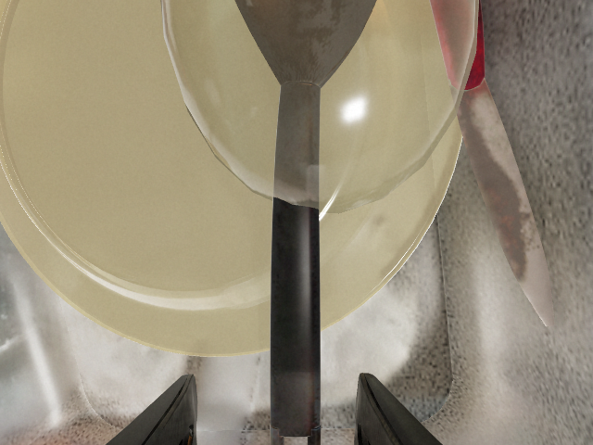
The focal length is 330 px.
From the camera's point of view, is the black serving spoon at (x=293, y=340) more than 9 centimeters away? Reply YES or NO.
YES
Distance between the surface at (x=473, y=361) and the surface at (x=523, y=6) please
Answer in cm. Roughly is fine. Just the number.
14
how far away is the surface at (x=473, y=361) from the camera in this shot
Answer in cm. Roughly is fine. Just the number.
15
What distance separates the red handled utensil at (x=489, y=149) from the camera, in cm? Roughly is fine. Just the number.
12
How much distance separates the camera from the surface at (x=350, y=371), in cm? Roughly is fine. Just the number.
16
